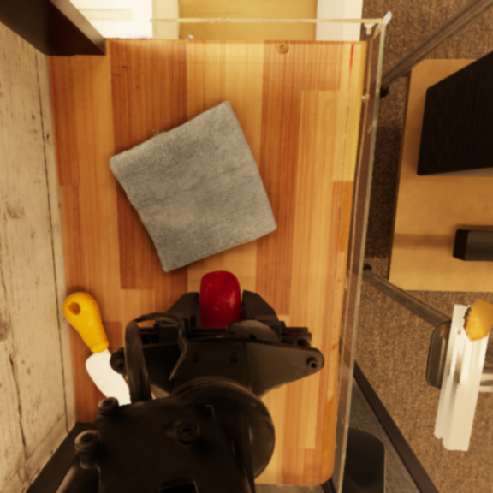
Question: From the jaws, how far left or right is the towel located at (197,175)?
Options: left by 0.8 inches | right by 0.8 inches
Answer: left by 0.8 inches

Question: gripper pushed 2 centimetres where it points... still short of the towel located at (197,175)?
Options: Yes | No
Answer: Yes

